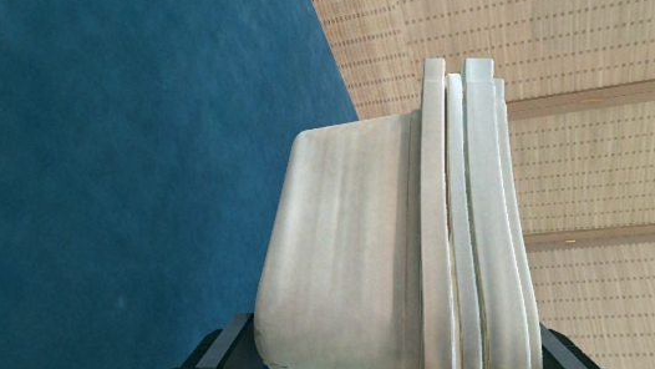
(1) Are the gripper fingertips closer than 400 millimetres to the spot at column 177, row 350? Write 1 for yes and 0 for no.
Solution: 1
(2) Which way, and how far, should the hand shift sideways to be centered on the spot at column 65, row 274? In millimeters, please.
Solution: 143 millimetres to the left
(3) What's the approach-axis offset to the spot at column 65, row 274 from the fingertips? In millimeters, please.
Solution: About 61 millimetres
